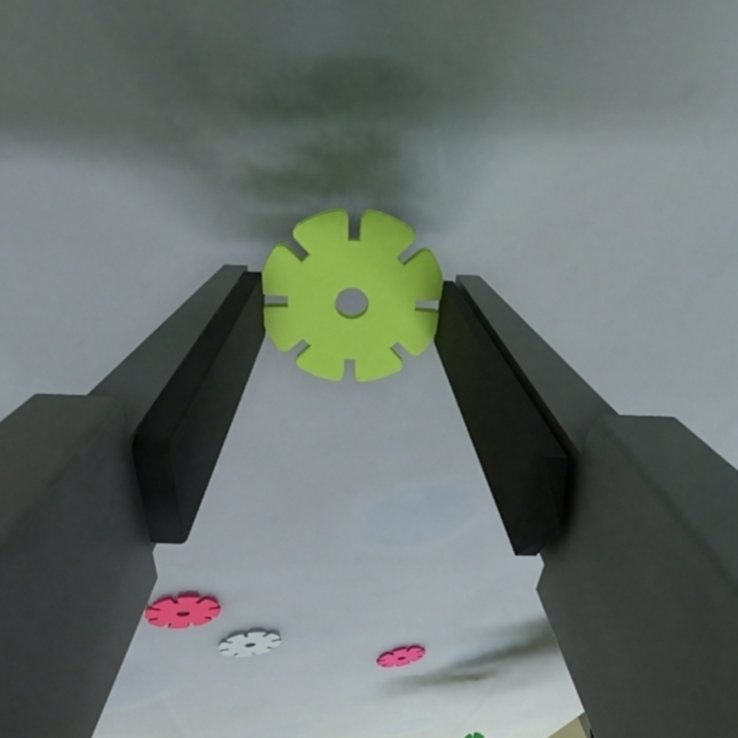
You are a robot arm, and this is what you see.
What forward distance along the tool axis separates the fingertips from the white snowflake block at (229,645)? Report lengths in mm. Leave out the unit. 65
Test item: indicate whether the pinkish red snowflake block at (208,604) is located left or right of the gripper. left
would 90mm of forward travel leave the gripper short of the pinkish red snowflake block at (208,604) no
I'm trying to aim at the white snowflake block at (229,645) — tell me the sideways and up/down shift. Report lengths in mm. 63 to the left / 219 down
